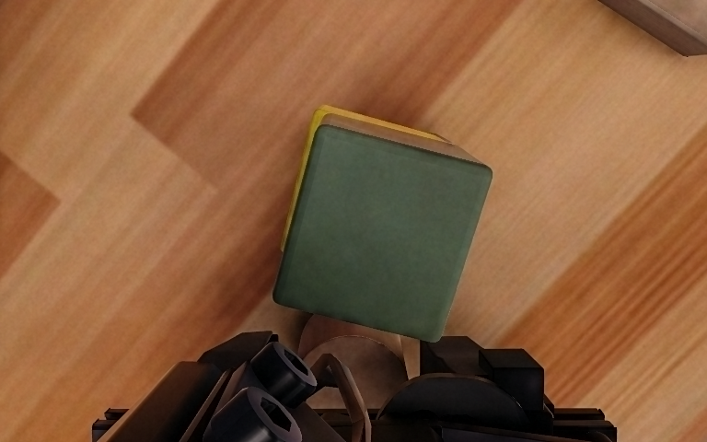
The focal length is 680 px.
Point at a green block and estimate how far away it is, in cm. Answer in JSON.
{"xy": [408, 203], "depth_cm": 9.8}
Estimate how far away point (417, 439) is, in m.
0.104
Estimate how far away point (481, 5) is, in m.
0.174
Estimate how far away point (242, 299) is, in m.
0.190
